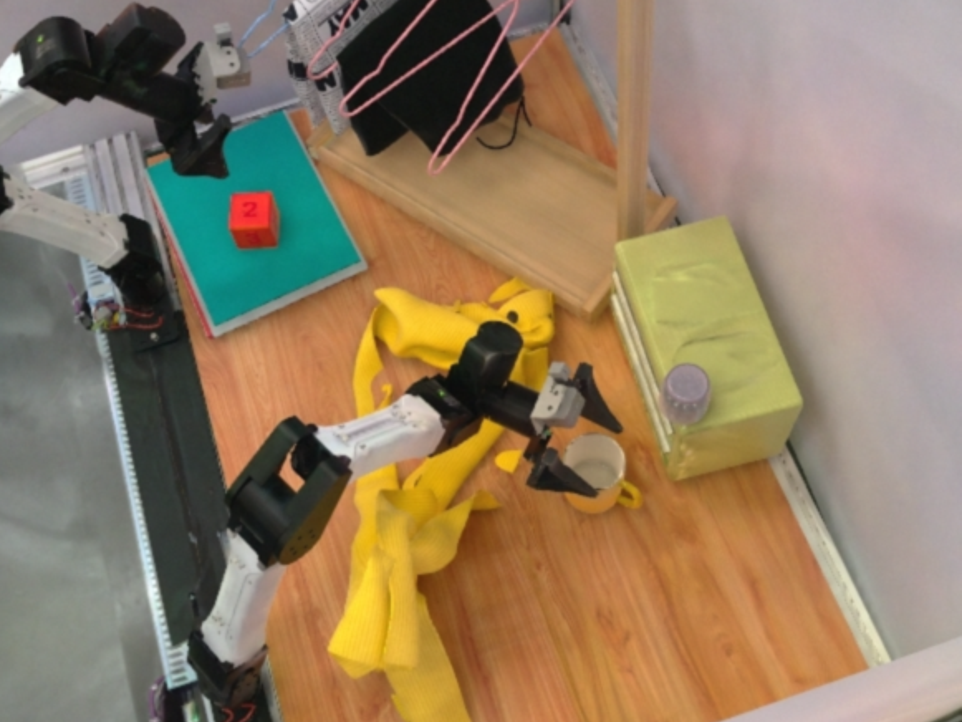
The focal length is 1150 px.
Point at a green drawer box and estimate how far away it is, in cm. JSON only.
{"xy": [661, 317], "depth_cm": 143.3}
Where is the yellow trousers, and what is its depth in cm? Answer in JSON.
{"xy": [406, 522], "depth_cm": 125.7}
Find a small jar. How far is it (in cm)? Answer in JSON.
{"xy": [669, 409], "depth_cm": 134.3}
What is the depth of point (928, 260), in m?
1.04
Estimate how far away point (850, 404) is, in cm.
134.8
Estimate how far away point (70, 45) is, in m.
1.26
